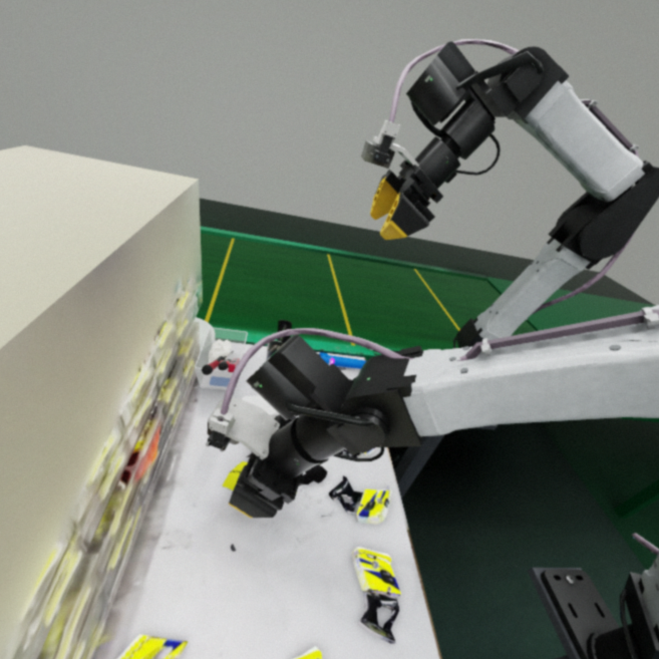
Comparing how far the yellow decal panel located at (365, 563) and the point at (522, 352) are from the camera, the nearer is the point at (522, 352).
Weighing the point at (159, 308) against the point at (456, 156) for camera distance, the nearer is the point at (159, 308).
Between the point at (173, 297) and the point at (502, 566), the lens is nearest to the point at (173, 297).
The range from the camera to the point at (104, 645) is 29.7 centimetres.
The point at (169, 215) is at a depth of 39.7 centimetres.
The distance of the yellow decal panel located at (365, 563) from the point at (522, 352) is about 34.2 centimetres.
